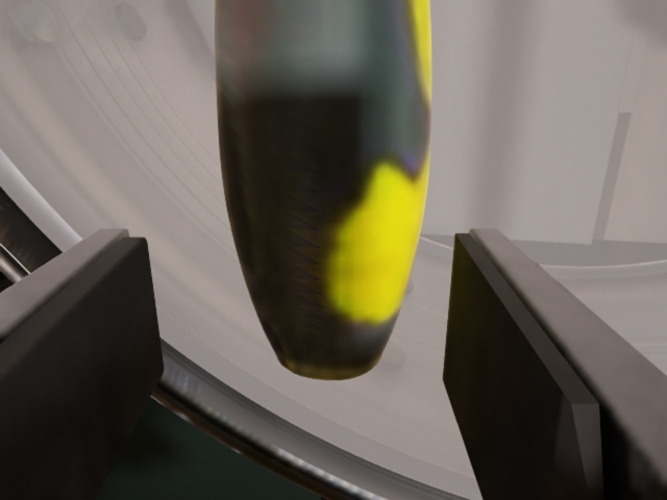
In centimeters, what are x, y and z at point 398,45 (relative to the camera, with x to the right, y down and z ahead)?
(0.8, -2.4, 6.1)

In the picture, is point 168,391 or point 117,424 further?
point 168,391

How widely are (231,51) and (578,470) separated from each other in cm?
5.6

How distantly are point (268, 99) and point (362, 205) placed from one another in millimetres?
17

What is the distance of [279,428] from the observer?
0.383 ft

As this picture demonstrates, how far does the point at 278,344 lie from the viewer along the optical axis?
8.0cm

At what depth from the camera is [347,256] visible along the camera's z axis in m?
0.068

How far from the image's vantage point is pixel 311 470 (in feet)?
0.367

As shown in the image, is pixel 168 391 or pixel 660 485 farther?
pixel 168 391

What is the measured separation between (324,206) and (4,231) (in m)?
0.075

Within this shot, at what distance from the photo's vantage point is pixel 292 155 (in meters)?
0.064

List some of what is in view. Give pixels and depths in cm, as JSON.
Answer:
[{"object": "black yellow screwdriver", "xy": [336, 239], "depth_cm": 6.7}]

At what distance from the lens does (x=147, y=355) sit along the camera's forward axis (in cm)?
7.4

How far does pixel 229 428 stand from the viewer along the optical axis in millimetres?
111

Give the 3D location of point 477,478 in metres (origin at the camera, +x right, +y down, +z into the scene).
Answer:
(0.017, 0.027, 0.061)

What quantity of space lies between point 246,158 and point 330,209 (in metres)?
0.013

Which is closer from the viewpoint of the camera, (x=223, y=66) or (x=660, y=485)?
(x=660, y=485)

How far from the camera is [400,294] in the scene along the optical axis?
77 millimetres
